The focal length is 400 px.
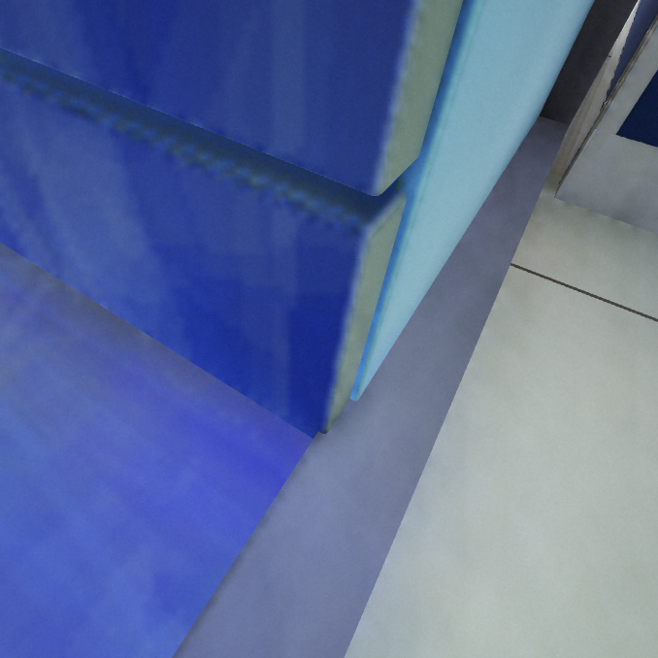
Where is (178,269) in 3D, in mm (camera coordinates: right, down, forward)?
(-40, -16, 105)

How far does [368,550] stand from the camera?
0.104 m

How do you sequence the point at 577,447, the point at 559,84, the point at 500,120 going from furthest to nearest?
the point at 559,84, the point at 577,447, the point at 500,120

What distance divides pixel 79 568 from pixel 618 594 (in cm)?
19.8

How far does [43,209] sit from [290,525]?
122 mm

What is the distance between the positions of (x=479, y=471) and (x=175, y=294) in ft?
0.484

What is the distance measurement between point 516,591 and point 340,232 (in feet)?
0.513

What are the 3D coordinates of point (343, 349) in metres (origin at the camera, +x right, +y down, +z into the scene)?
(0.003, 0.005, 0.090)

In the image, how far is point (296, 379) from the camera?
0.360 ft

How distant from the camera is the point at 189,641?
0.089 m

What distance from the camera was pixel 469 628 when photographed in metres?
0.144

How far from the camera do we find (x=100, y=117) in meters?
0.082

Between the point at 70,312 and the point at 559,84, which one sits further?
the point at 559,84

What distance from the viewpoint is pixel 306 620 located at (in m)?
0.094

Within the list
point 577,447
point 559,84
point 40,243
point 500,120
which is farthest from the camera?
point 559,84

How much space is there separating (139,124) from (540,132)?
0.944 feet

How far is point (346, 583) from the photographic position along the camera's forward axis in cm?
9.9

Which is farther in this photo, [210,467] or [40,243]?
[210,467]

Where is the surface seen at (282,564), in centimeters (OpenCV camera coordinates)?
(-1.2, 5.8, 10.0)

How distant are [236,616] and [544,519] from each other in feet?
0.444

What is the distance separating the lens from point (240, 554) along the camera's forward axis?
0.329 ft

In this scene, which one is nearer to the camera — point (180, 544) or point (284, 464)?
point (180, 544)

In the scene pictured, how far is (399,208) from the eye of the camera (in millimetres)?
73
